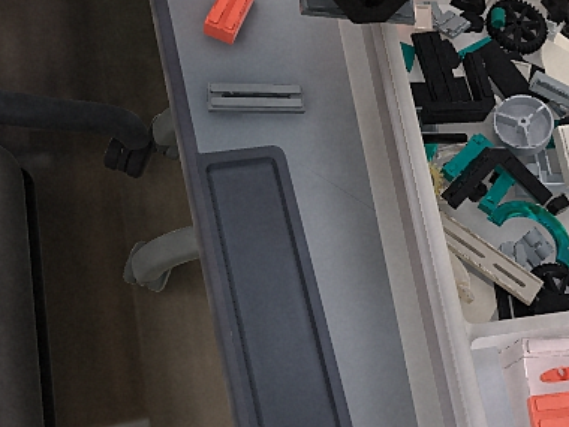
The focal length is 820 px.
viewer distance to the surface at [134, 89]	1129 mm
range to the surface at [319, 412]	372 mm
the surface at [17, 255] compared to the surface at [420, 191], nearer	the surface at [420, 191]
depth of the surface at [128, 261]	988 mm
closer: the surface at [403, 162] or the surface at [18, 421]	the surface at [403, 162]
